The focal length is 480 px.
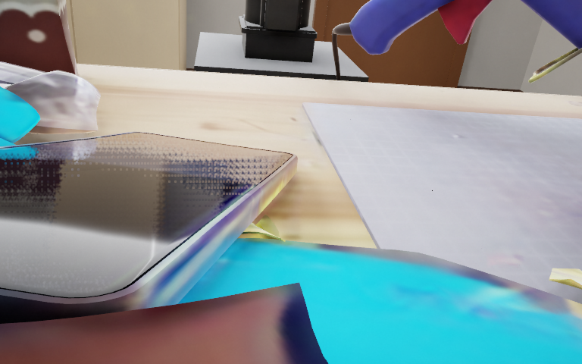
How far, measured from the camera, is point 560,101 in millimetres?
376

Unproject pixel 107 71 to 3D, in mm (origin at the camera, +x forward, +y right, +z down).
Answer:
(326, -124, -75)

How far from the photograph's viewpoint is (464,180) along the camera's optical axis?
221mm

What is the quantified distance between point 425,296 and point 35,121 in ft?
0.442

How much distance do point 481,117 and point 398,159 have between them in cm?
10.9

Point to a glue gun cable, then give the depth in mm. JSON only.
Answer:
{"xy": [344, 30], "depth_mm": 294}

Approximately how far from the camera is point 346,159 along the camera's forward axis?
227mm

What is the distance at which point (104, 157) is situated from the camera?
0.463ft

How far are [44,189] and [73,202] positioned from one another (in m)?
0.011

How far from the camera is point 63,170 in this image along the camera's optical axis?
0.381ft

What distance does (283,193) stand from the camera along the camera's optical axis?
0.196m

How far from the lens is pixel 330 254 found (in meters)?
0.119

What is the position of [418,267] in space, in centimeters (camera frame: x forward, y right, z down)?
(11.7, 3.1, 2.1)

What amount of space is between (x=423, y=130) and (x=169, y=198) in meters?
0.204

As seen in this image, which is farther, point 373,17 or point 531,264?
point 373,17

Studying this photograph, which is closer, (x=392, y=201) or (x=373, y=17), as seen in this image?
(x=392, y=201)

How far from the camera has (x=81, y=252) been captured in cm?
6.7

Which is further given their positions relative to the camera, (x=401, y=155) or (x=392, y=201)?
(x=401, y=155)
